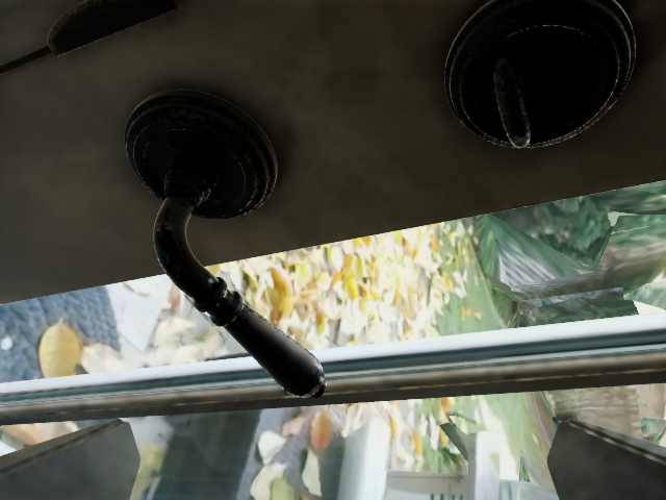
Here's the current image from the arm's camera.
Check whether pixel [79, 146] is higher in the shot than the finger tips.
yes
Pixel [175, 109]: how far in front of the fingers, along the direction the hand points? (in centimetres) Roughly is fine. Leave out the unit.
16
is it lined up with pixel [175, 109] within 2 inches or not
no
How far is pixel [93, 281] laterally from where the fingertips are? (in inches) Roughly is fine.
left: 6
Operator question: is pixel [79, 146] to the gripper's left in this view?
yes
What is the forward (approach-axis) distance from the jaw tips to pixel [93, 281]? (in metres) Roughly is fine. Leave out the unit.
0.21
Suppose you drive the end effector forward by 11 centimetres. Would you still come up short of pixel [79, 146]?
yes
